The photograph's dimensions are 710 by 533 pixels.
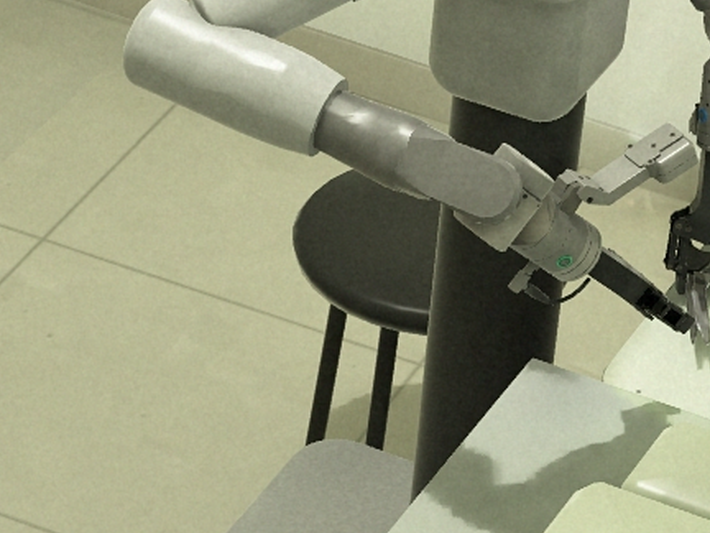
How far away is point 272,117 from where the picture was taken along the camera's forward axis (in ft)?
12.665

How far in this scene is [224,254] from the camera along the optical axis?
5687 millimetres

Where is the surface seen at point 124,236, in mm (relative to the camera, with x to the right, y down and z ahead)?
(-298, -39, 5704)

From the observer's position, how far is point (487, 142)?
4.266m

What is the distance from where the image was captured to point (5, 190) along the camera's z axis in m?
5.770

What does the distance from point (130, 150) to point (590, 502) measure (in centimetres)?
240.2

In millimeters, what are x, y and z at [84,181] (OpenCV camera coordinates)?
(-355, -111, 5801)

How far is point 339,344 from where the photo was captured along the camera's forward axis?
16.780 ft

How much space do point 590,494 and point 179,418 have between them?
187.8 centimetres

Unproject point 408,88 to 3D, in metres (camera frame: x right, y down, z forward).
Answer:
(0.072, -0.241, 5.989)

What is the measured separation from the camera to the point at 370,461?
489.4cm

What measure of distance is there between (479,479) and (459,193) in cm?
31.5

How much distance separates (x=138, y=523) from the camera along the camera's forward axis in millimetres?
5209

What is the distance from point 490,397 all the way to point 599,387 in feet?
1.068

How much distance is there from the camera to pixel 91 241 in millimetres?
5688

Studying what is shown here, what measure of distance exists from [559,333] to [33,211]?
70.6 cm

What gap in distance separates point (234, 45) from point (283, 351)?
1675mm

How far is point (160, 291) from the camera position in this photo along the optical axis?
18.392ft
